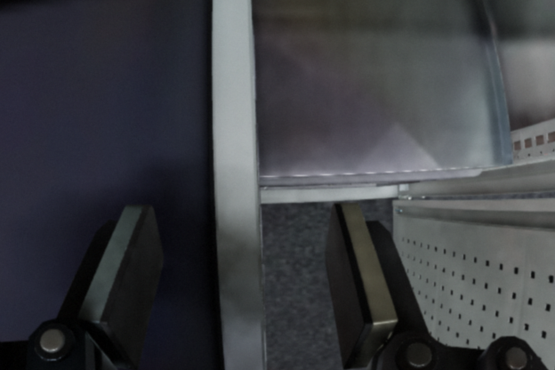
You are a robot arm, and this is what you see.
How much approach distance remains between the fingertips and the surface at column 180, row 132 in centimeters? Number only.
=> 5.1
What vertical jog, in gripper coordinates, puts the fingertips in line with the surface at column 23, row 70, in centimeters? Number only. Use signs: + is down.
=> -2.4
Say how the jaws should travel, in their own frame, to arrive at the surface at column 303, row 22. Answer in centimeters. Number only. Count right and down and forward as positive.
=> (+6.5, +2.9, +42.1)
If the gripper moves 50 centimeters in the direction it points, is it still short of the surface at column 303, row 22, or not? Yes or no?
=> no
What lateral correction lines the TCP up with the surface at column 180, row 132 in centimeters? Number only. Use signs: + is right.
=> -2.7
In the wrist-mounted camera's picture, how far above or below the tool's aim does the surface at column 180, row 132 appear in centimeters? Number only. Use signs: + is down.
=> -0.1
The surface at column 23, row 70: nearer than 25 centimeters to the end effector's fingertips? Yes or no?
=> yes
